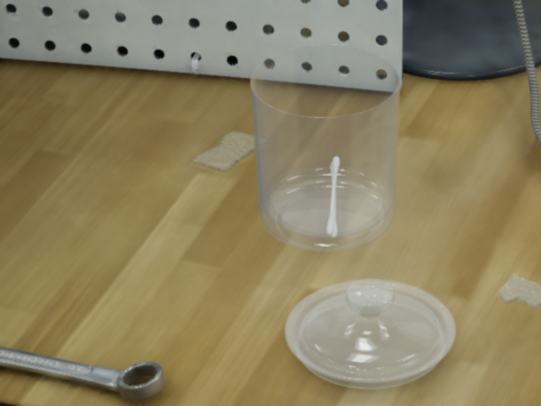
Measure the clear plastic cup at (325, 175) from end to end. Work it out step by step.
Real span ≈ 12.5 cm
Edges: (325, 44), (325, 251)
Span in pixels = 251 - 44 = 207 px
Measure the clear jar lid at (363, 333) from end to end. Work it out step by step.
Real span ≈ 9.3 cm
Edges: (284, 333), (455, 333)
Span in pixels = 455 - 284 = 171 px
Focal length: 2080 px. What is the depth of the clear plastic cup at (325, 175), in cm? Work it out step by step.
Depth = focal length · real span / span in pixels = 2080 · 12.5 / 207 = 125.6 cm
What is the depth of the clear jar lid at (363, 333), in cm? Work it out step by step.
Depth = focal length · real span / span in pixels = 2080 · 9.3 / 171 = 113.1 cm
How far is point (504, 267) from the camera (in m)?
1.208
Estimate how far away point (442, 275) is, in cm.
120.2
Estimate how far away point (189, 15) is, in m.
1.375
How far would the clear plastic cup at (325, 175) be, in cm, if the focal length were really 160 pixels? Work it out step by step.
Depth = focal length · real span / span in pixels = 160 · 12.5 / 207 = 9.7 cm
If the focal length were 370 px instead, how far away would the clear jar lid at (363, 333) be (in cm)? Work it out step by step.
Depth = focal length · real span / span in pixels = 370 · 9.3 / 171 = 20.1 cm
